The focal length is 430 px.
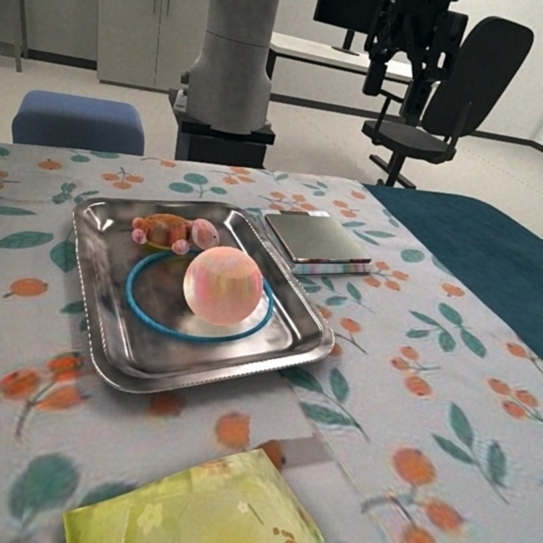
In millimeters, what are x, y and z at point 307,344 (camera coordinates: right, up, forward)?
(29, -59, 347)

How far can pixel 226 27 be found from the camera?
669 millimetres

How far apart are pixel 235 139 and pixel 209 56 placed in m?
0.138

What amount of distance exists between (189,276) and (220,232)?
0.160 meters

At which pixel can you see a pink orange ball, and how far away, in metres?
[216,276], 0.314 metres

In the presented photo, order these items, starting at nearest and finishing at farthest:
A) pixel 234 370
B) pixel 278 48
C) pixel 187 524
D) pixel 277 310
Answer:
pixel 187 524 → pixel 234 370 → pixel 277 310 → pixel 278 48

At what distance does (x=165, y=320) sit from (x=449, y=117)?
2229 mm

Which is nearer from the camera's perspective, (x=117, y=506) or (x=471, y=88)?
(x=117, y=506)

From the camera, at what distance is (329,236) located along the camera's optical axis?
502 millimetres

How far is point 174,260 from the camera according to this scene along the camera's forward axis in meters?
0.413

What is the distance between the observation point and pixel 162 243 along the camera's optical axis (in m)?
0.404

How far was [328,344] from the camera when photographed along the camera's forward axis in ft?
1.120

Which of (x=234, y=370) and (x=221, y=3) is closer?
(x=234, y=370)

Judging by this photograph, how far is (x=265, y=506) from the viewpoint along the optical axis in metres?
0.225

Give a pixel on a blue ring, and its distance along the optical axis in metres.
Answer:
[256, 327], 0.357 metres

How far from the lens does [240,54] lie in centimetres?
68.8

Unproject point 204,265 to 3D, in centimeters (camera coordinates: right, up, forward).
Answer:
(-5.0, 0.4, 31.9)

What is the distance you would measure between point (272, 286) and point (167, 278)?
0.322 feet

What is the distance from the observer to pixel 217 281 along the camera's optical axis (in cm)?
31.3

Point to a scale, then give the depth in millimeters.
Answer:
[313, 249], 466 millimeters

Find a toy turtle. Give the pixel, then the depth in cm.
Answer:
(208, 237), 41.2 cm
